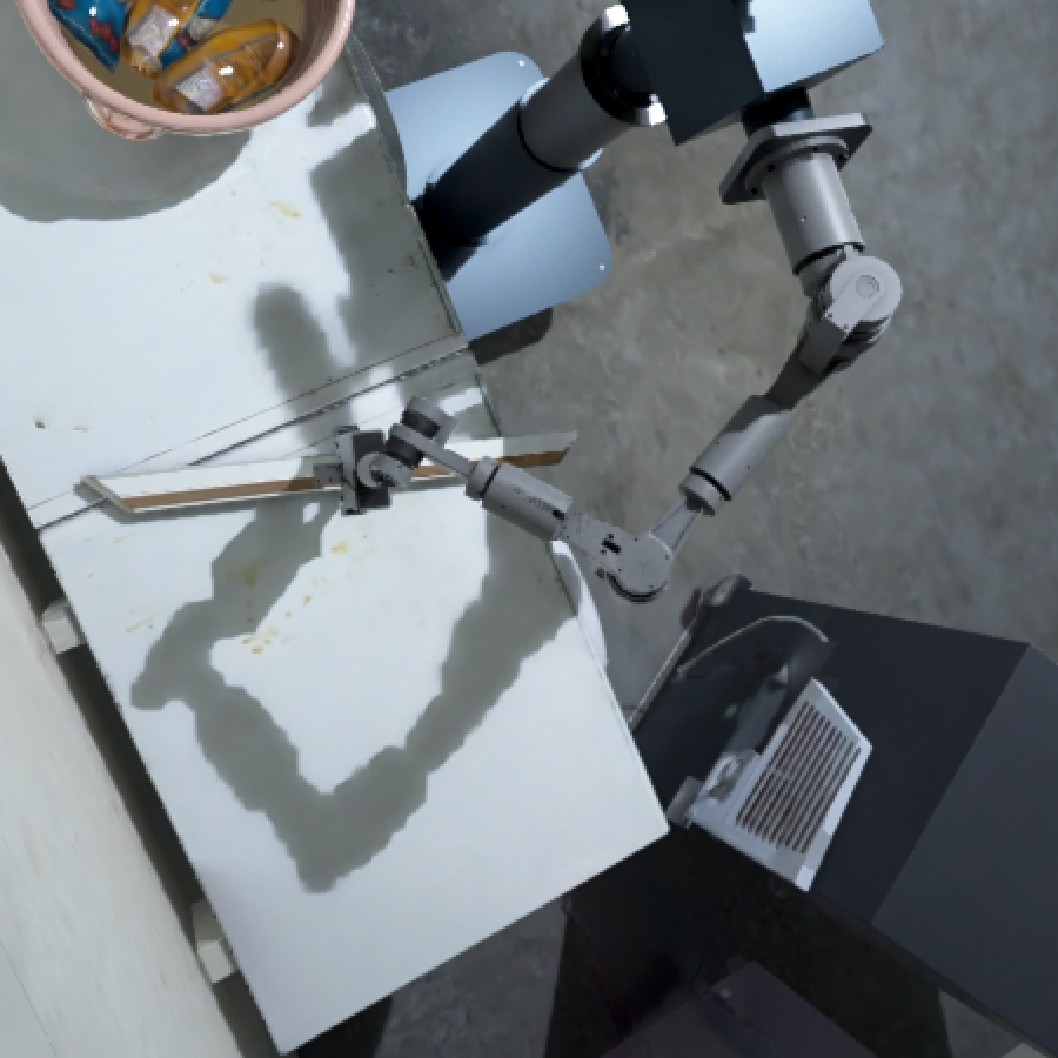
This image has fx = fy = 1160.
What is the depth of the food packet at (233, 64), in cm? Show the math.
Actual span ≈ 20.1 cm
Edges: (160, 102), (295, 34)
Apparent span = √((295 - 160)² + (102 - 34)²) = 151 px
Depth = focal length × actual span / apparent span = 1160 × 20.1 / 151 = 154.4 cm
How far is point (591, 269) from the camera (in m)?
2.48
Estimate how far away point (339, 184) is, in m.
1.62
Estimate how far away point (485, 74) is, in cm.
242.0
